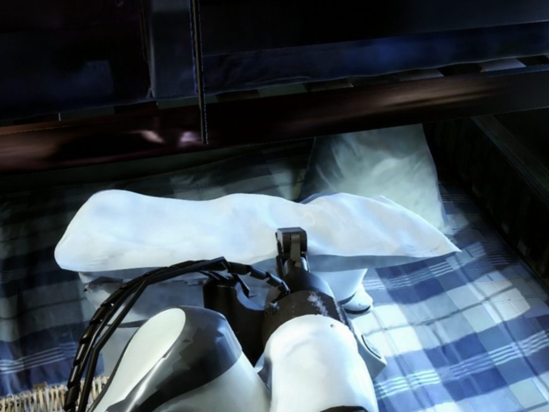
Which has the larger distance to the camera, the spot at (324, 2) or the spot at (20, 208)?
spot at (20, 208)
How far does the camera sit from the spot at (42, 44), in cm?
108.4
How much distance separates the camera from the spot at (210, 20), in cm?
109.8
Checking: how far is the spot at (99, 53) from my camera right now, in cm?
110.8
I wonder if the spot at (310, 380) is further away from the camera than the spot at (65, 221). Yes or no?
No.
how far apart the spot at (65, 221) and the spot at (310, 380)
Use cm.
167.6
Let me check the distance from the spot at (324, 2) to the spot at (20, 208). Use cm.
141.8
